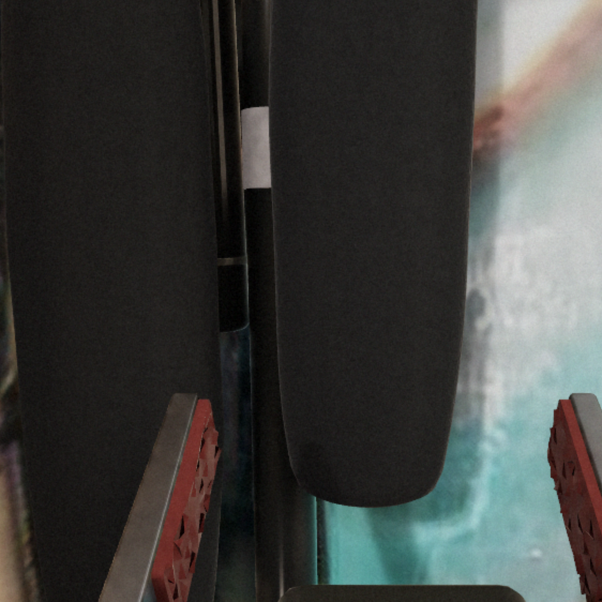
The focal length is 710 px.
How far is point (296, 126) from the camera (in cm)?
17.9
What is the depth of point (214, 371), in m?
0.20
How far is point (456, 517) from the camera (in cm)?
23.3
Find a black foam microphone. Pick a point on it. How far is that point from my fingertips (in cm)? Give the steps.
Where the fingertips would meet: pixel (383, 426), depth ≈ 14.8 cm
Black foam microphone: pixel (377, 99), depth ≈ 17.1 cm
Forward = object depth - fingertip depth = 17.1 - 14.8 = 2.3 cm
Right of the fingertips ≈ -0.1 cm
Down from the fingertips ≈ -7.4 cm
Straight-line distance = √(forward² + right² + down²) = √(2.3² + (-0.1)² + (-7.4)²) = 7.7 cm
